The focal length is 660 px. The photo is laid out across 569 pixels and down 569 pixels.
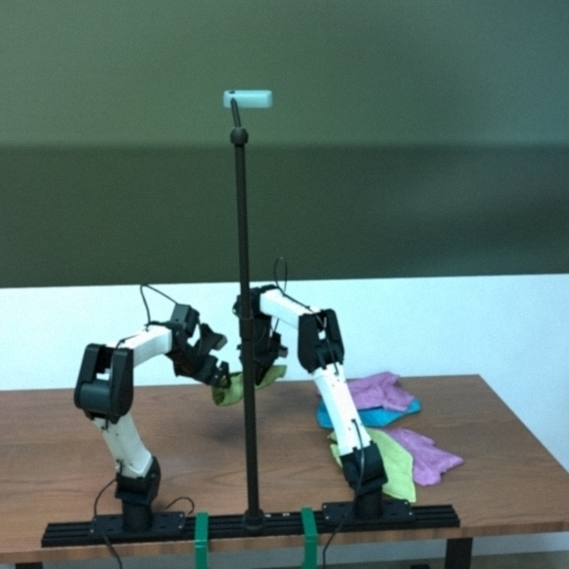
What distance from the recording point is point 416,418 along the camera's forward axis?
195.8 centimetres

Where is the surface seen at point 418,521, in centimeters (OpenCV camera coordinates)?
(29.5, 52.2, 146.1)

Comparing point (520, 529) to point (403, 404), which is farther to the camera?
point (403, 404)

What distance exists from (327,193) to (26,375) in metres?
1.119

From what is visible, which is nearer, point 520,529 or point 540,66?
point 520,529

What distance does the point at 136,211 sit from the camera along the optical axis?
2013mm

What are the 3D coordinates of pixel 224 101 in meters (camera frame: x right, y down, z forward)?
(-0.110, -0.336, 1.220)

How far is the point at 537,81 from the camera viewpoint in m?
2.016

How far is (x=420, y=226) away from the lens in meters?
2.110

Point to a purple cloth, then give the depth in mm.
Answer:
[377,386], 2068 mm

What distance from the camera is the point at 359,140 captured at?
2.016 meters

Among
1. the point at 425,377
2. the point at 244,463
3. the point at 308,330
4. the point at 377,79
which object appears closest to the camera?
the point at 308,330

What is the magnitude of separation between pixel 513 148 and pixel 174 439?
52.99 inches

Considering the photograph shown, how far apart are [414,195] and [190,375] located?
94.6 cm

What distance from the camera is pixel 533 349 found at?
2265mm

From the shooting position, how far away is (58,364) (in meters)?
2.121

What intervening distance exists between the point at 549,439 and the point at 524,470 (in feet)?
2.500

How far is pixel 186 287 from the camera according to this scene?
208.9cm
